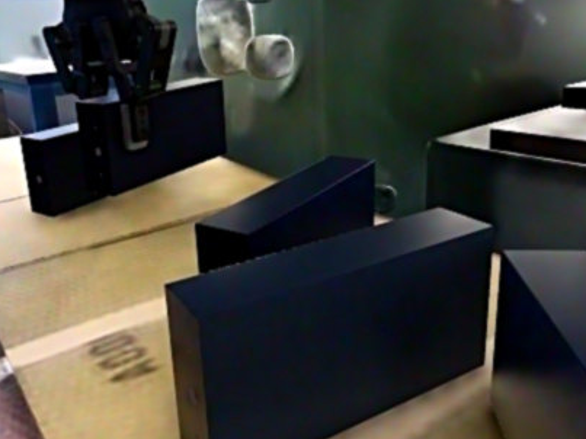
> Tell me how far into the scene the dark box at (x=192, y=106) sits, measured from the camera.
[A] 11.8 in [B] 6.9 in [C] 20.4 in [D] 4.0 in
[C]
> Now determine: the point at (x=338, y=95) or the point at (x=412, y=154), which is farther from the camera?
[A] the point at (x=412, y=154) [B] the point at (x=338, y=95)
[A]
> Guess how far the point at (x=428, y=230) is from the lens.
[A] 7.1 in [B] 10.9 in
[B]
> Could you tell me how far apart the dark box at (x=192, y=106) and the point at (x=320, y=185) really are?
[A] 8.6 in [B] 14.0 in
[A]
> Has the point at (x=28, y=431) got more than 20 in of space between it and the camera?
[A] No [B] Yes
[A]
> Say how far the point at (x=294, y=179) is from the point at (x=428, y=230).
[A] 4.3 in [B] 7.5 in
[A]
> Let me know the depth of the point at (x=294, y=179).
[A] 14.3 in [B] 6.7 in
[A]
